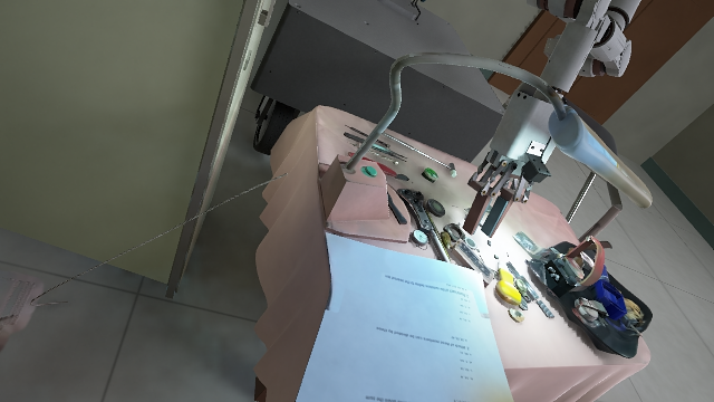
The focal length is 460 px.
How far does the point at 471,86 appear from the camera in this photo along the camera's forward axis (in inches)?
42.90

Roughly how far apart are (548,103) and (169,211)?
0.550 m

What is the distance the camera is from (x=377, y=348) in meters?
0.448

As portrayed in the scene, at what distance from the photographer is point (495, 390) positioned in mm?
491

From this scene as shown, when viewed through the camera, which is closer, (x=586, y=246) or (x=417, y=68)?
(x=586, y=246)

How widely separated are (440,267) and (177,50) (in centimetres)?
41.3

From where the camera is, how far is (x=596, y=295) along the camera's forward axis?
74.8cm

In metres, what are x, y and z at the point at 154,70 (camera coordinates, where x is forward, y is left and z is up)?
(0.565, 0.247, 0.158)

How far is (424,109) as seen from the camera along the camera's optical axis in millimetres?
1028

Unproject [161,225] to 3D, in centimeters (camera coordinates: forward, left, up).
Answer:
(70.5, 29.8, -3.6)

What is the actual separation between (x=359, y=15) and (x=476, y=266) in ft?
2.179

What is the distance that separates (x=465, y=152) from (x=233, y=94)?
0.684 meters

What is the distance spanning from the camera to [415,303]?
520mm

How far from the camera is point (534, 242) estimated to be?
78.6 centimetres

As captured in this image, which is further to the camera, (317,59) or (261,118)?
(261,118)

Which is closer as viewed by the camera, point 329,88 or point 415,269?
point 415,269

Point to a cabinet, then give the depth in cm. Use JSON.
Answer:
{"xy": [247, 37], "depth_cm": 52.8}

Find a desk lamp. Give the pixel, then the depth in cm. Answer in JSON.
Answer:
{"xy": [349, 183], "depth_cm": 52.9}

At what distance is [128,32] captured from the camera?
1.765 ft
